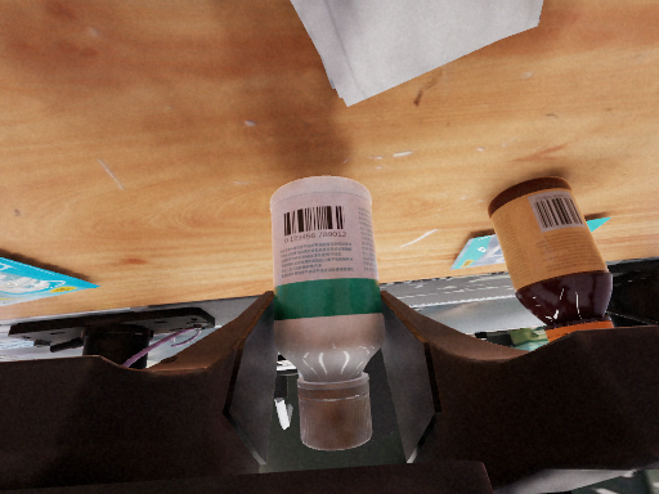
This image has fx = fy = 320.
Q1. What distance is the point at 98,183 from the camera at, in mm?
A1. 150

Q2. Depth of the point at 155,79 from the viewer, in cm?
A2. 10.5

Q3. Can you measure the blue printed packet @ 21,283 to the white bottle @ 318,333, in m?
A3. 0.233

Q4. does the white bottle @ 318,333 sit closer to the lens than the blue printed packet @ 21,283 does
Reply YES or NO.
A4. YES

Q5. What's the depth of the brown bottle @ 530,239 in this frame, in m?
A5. 0.174

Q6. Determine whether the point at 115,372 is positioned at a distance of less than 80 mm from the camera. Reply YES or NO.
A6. YES

